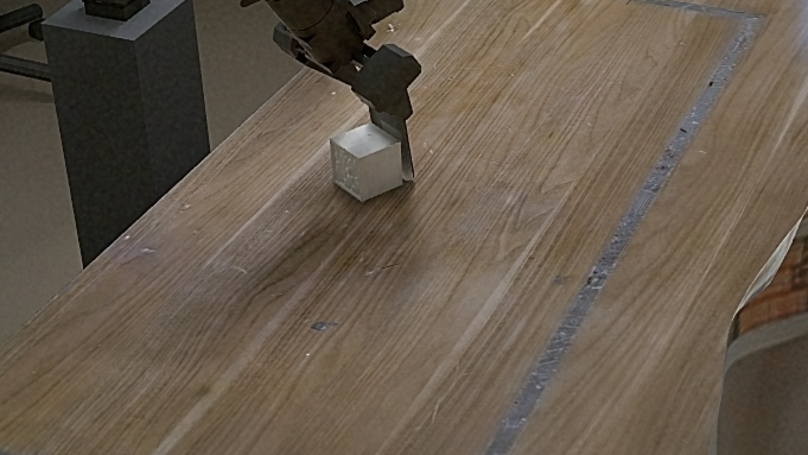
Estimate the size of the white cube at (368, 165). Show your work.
Real span ≈ 7.3 cm
Opposite edges: (354, 129), (379, 193)
Apparent span = √((379 − 354)² + (193 − 129)²) = 69 px
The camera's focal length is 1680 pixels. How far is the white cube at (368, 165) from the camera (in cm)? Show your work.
Depth = focal length × real span / apparent span = 1680 × 7.3 / 69 = 177.7 cm
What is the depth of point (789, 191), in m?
1.73
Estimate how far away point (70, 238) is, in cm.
329.6
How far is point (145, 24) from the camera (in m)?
2.12
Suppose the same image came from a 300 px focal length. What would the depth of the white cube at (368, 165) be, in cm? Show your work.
Depth = focal length × real span / apparent span = 300 × 7.3 / 69 = 31.7 cm
